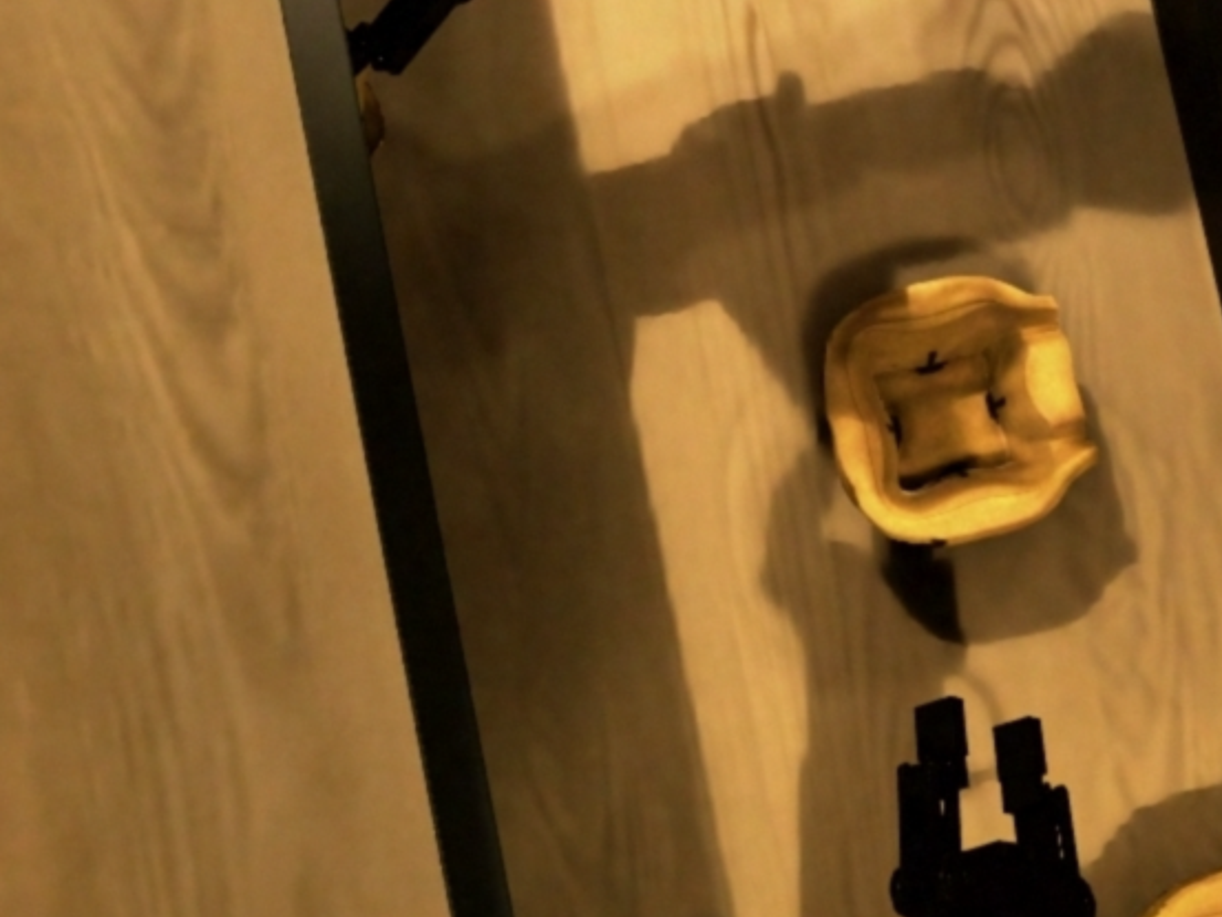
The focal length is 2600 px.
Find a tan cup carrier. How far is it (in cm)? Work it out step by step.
Pixel: (929, 412)
Edge pixels: (918, 282), (990, 534)
Size in the image = sqrt((990 - 918)^2 + (534 - 282)^2) = 262 px
True size: about 11.4 cm
Distance from the camera = focal length * true size / size in the image = 2600 * 11.4 / 262 = 113.1 cm
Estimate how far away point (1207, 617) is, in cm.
118.0
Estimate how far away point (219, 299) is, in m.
0.866
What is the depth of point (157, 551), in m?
0.851
